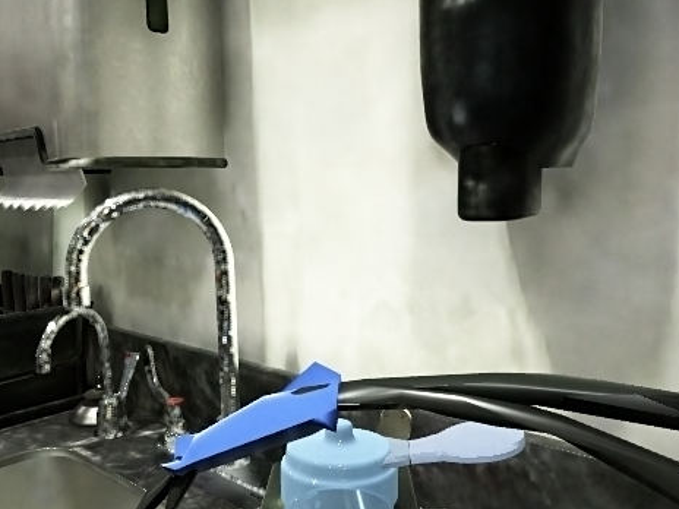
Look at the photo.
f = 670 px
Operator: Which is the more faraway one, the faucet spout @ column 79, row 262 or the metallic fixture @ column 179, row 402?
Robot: The metallic fixture.
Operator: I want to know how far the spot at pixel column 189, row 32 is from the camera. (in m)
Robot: 0.672 m.
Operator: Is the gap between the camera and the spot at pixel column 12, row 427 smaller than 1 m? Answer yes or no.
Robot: Yes.
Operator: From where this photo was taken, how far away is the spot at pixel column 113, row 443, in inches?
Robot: 31.2 in.
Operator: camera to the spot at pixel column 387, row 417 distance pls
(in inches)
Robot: 22.2 in.
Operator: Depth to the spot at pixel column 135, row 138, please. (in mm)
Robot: 632 mm.
